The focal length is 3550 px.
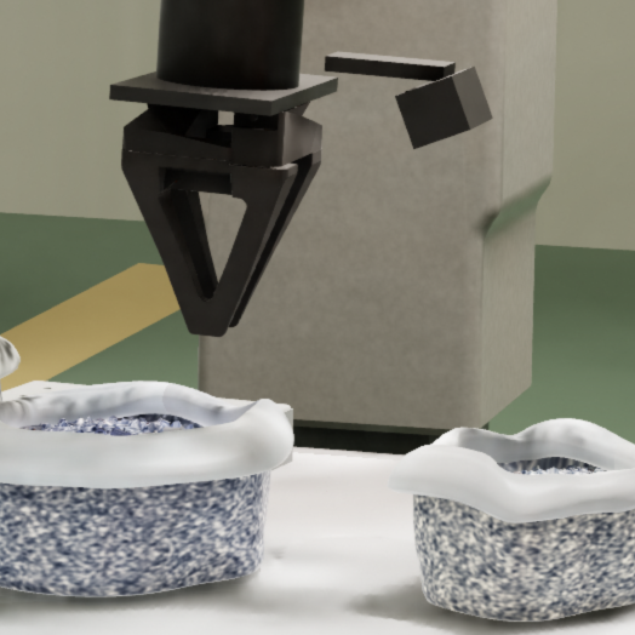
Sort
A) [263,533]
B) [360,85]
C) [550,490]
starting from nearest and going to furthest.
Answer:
[550,490], [263,533], [360,85]

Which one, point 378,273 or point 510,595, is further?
point 378,273

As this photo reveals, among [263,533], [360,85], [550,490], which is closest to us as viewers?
[550,490]

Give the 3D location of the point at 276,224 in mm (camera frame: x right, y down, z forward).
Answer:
(-16, -37, 1437)

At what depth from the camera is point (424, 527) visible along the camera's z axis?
4.546ft

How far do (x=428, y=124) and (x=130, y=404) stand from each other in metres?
0.195

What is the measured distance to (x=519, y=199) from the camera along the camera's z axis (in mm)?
2012

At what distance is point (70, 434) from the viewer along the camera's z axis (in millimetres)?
1398

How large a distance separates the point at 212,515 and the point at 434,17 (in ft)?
1.979

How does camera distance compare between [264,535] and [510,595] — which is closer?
[510,595]

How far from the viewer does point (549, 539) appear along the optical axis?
1360 mm

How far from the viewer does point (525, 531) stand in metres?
1.357

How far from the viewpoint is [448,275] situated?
6.460 ft

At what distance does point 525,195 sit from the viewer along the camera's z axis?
6.651 feet

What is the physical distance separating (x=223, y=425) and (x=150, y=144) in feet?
0.381

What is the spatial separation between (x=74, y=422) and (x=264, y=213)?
14.8 centimetres

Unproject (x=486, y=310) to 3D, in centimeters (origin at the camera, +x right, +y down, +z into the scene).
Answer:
(9.5, -0.4, 198.5)

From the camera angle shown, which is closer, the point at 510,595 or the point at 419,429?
the point at 510,595

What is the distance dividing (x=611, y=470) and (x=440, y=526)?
3.46 inches

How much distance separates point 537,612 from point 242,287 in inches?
6.92

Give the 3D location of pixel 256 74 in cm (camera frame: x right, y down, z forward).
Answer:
(-2.4, -9.5, 139.0)

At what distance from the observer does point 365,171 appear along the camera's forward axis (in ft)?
6.471

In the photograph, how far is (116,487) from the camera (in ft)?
4.516
